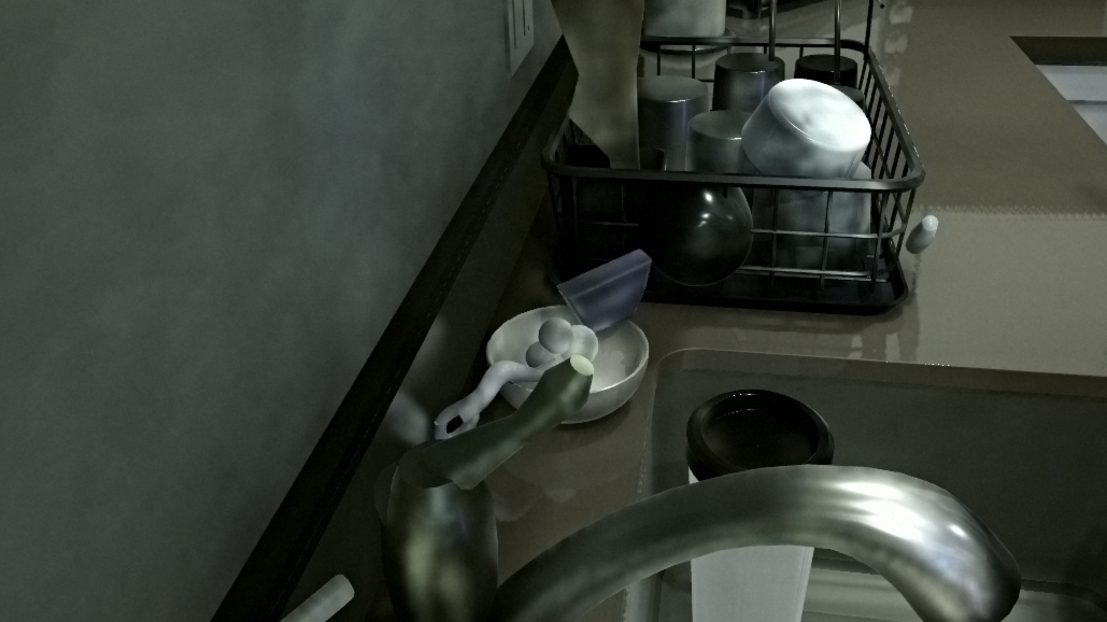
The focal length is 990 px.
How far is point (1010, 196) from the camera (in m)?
1.018
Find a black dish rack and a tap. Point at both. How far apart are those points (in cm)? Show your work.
Black dish rack: pixel (743, 238), depth: about 79.5 cm
Tap: pixel (535, 418), depth: about 37.7 cm
Gap across the image: about 17.9 cm
Depth gap = 79.5 - 37.7 = 41.8 cm
Straight-line distance = sqrt(gap across the image^2 + depth gap^2) = sqrt(17.9^2 + 41.8^2) = 45.5 cm
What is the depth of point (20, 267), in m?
0.292
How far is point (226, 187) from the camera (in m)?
0.412
